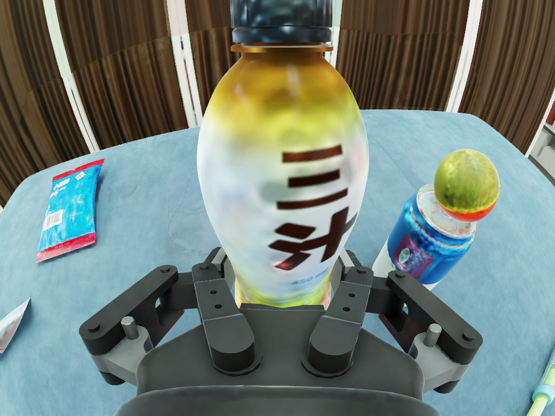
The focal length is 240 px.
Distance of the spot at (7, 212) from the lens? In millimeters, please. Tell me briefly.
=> Relative to the camera, the spot at (7, 212) sits at a depth of 308 mm.
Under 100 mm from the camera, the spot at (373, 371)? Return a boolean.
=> true
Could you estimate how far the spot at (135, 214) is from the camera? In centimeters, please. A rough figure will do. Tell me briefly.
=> The spot at (135, 214) is at a depth of 30 cm.
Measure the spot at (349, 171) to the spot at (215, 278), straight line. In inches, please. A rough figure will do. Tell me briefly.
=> Between the spot at (349, 171) and the spot at (215, 278), the distance is 3 in.
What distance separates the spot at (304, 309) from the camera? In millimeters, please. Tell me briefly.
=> The depth of the spot at (304, 309) is 84 mm.
